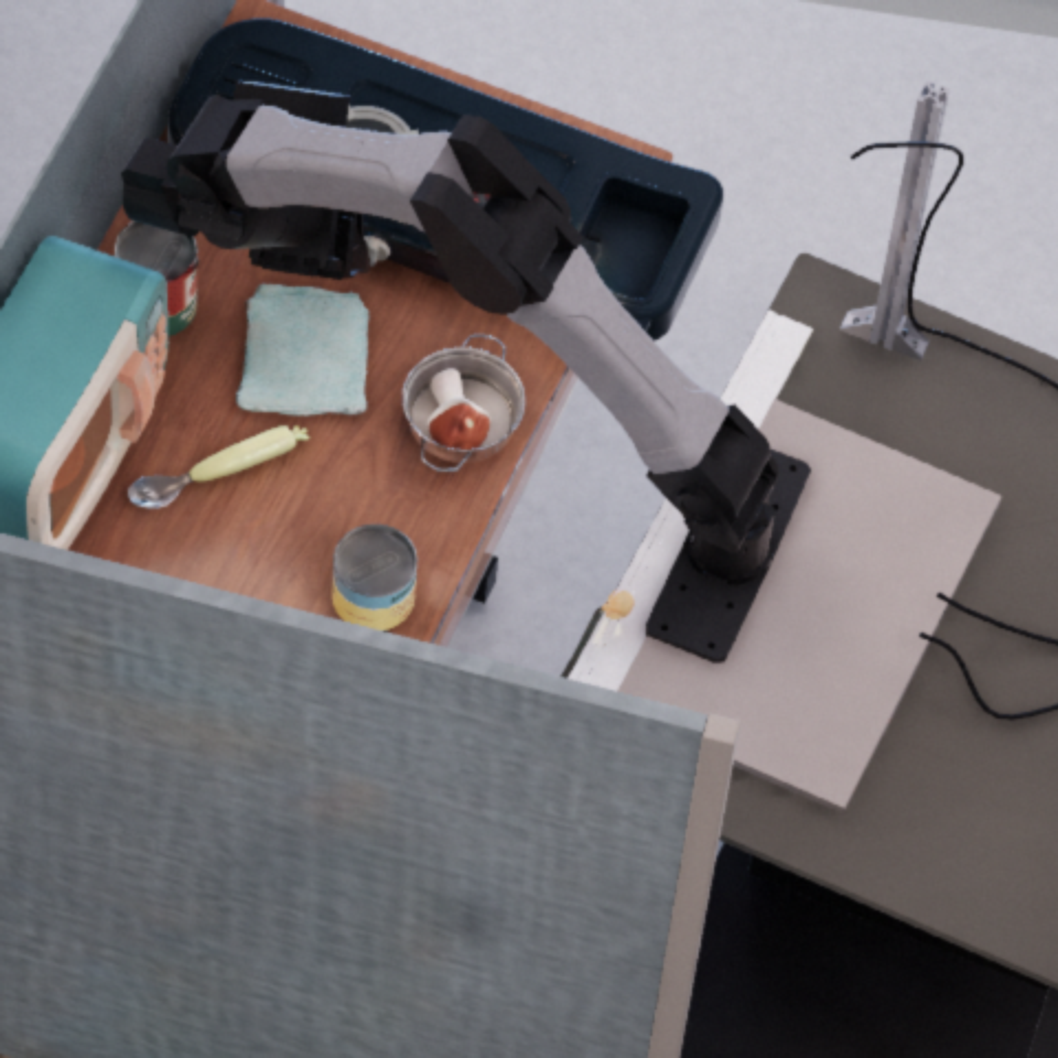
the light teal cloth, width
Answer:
Approx. 0.10 metres
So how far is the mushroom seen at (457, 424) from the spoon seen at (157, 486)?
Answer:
Approx. 0.24 metres
